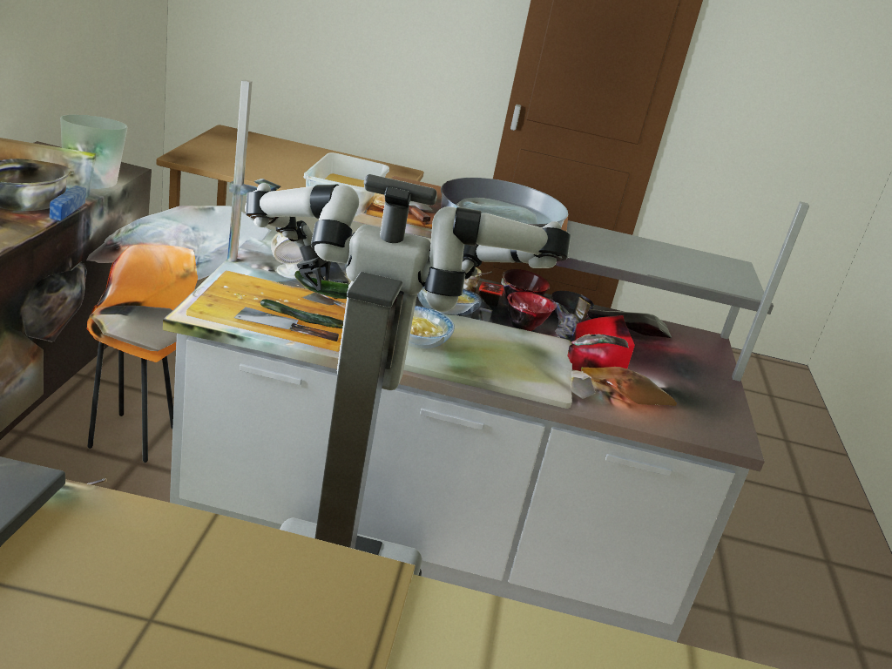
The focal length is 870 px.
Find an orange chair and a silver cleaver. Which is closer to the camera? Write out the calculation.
Orange chair: at (127, 280), depth ~ 328.0 cm
Silver cleaver: at (328, 335), depth ~ 265.0 cm
Depths: 265.0 < 328.0
Answer: silver cleaver
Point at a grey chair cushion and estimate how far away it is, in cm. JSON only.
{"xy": [131, 323], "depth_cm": 317.1}
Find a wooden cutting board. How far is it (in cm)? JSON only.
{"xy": [247, 292], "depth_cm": 284.8}
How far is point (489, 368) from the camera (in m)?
2.683
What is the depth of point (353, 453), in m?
2.231
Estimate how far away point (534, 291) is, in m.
3.091
